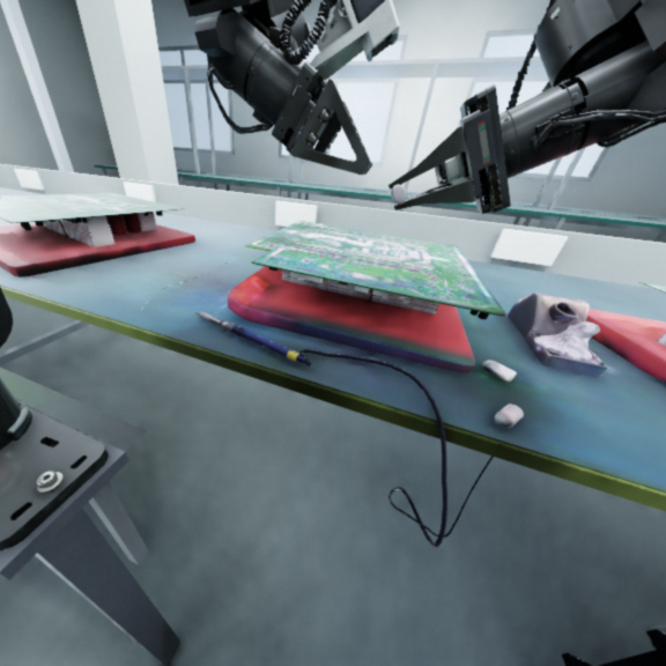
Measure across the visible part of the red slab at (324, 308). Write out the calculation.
Actual span: about 36.0 cm
Endpoints: (233, 288), (468, 342)
Span in the image = sqrt((468 - 233)^2 + (342 - 288)^2) = 241 px
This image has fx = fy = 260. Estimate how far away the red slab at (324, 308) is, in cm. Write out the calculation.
Depth = focal length * actual span / span in the image = 260 * 36.0 / 241 = 38.8 cm
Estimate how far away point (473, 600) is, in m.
0.727
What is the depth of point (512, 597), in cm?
73.8
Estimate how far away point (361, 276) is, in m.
0.354
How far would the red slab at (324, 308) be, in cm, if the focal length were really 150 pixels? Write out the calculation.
Depth = focal length * actual span / span in the image = 150 * 36.0 / 241 = 22.4 cm
